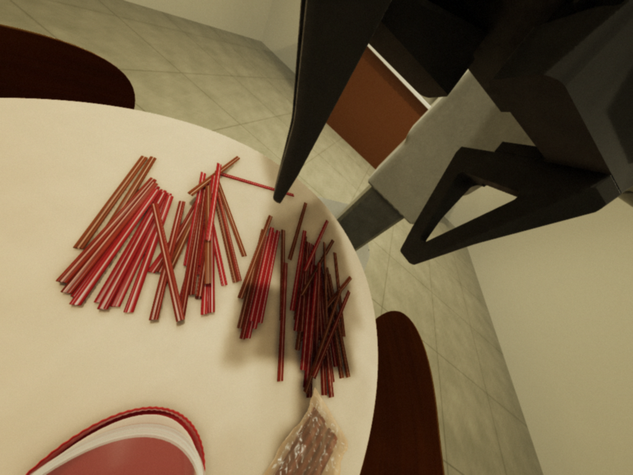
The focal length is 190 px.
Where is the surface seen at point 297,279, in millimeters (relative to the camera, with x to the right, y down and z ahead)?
(-25, 56, 251)

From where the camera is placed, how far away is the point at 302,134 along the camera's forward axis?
58 mm

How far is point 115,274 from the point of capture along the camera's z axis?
158 mm

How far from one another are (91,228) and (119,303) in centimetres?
7.4

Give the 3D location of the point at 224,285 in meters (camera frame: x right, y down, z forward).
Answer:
(-0.098, 0.051, 0.201)

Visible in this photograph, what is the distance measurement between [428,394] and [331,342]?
31.6 cm

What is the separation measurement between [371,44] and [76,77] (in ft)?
1.96

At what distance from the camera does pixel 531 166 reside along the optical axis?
0.09 metres

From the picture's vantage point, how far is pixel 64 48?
0.33m

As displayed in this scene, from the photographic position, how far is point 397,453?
35.7 centimetres

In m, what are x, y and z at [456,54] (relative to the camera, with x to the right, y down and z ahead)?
(0.058, -0.075, 0.078)

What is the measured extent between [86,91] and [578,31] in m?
0.67

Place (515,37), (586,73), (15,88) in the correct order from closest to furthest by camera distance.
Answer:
(586,73)
(515,37)
(15,88)

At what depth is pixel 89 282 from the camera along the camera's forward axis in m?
0.15

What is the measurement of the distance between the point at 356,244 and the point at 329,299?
1.233ft

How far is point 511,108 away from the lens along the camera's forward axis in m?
0.07

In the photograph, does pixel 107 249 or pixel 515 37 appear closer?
pixel 515 37

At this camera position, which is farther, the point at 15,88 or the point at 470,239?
the point at 15,88

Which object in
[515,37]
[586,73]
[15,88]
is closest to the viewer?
[586,73]

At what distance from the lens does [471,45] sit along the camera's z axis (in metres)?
0.08

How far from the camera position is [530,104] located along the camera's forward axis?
0.198 feet

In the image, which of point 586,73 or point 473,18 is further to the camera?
point 473,18

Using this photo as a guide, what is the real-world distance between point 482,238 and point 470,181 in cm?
4.5
